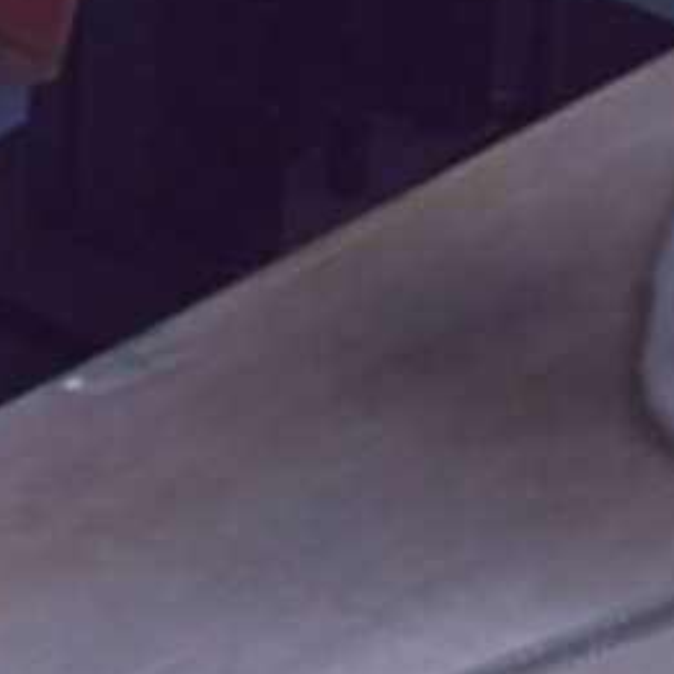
Could you figure out which of point [613, 365] and point [78, 65] is farther away?
point [78, 65]
i need the depth for point [375, 81]
I need it in meters. Roughly is fine.
1.9 m
Am I right that point [45, 233] is closer to the camera than point [104, 419], or not?
no
Depth of point [398, 365] from the viewer, in meters? Roughly is fine.
1.5 m
